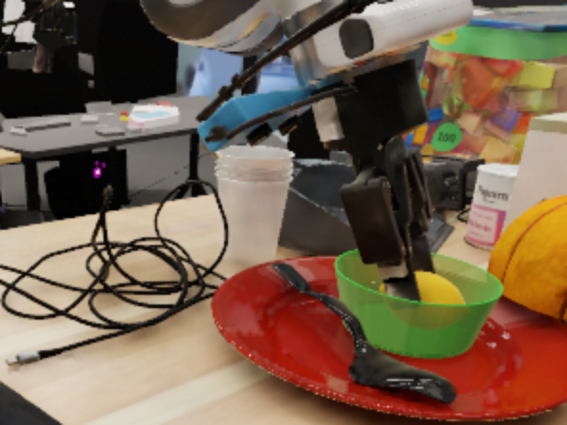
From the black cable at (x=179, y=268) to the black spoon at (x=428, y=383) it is 26cm.
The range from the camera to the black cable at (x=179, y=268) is 53cm.
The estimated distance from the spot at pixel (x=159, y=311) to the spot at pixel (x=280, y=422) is 17cm.
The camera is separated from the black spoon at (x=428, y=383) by 36cm.
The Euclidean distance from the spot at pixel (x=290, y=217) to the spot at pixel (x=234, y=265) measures 9cm.
